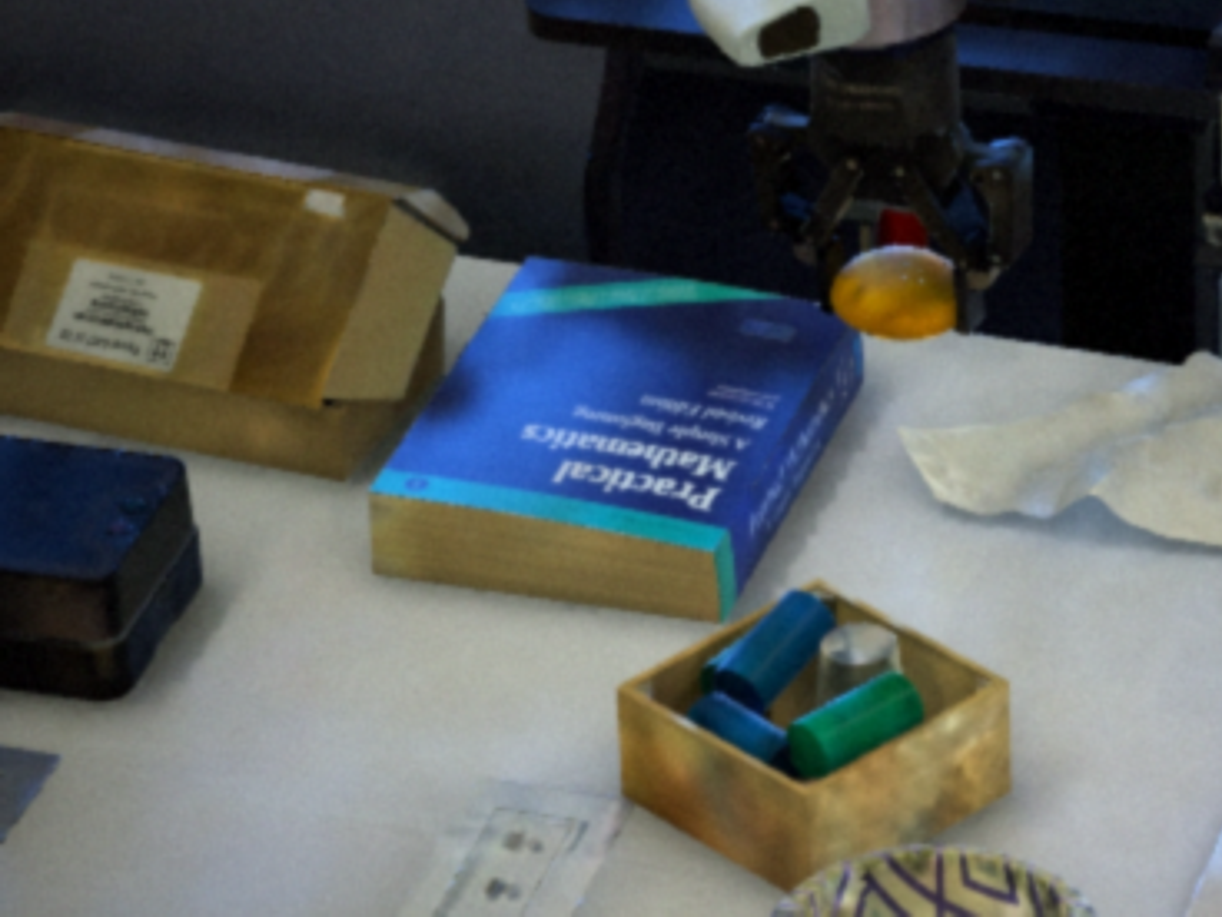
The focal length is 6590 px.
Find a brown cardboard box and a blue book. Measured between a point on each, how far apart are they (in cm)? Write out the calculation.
Brown cardboard box: pixel (157, 347), depth ~ 337.0 cm
Blue book: pixel (579, 426), depth ~ 330.4 cm
Difference across the image ~ 22.2 cm
Depth difference = 337.0 - 330.4 = 6.6 cm
Distance = sqrt(difference across the image**2 + depth difference**2) = sqrt(22.2**2 + 6.6**2) = 23.2 cm
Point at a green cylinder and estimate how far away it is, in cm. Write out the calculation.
Pixel: (874, 706)
Edges: (790, 759), (915, 692)
Span in pixels = sqrt((915 - 790)**2 + (759 - 692)**2) = 142 px
Real span ~ 6.6 cm
Distance = focal length * real span / span in pixels = 6590 * 6.6 / 142 = 306.3 cm
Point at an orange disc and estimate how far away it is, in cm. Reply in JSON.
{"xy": [908, 280], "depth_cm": 324.6}
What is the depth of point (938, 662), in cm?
309.9
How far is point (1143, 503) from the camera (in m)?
3.28
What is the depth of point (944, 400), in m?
3.41
